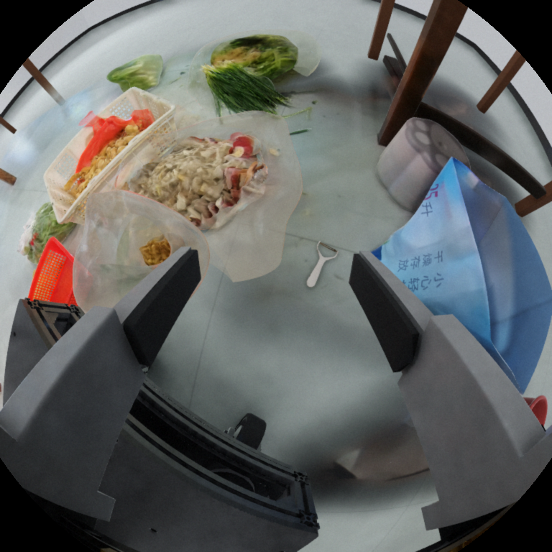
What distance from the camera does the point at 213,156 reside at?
57.0 centimetres

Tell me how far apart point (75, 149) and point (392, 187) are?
1.106m

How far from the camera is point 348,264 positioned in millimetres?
562

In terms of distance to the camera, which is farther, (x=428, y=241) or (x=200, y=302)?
(x=200, y=302)

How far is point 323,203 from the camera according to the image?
593 millimetres

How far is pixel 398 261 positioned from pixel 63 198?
103.9 centimetres

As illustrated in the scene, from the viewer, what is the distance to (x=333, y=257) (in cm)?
55.8

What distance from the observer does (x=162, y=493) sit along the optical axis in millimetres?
142

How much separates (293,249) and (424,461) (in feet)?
2.629

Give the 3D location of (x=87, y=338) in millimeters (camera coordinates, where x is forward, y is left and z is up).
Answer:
(29, 32, -11)

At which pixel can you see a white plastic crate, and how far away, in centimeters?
[103,180], 46.9 centimeters

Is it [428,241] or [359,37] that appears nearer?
[428,241]

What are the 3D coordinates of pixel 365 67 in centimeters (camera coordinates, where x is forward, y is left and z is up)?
(75.4, -46.0, 107.3)

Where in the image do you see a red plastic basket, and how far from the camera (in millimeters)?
[65, 295], 537 millimeters

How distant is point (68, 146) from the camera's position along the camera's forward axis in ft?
1.578

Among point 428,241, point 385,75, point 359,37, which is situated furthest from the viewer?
point 359,37

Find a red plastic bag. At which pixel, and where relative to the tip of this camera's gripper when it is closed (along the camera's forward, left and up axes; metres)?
[105,131], offset (0.446, 0.602, 0.505)

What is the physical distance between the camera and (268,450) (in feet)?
1.552

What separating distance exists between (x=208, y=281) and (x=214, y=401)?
1.007ft

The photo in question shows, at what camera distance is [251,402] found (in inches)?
19.66
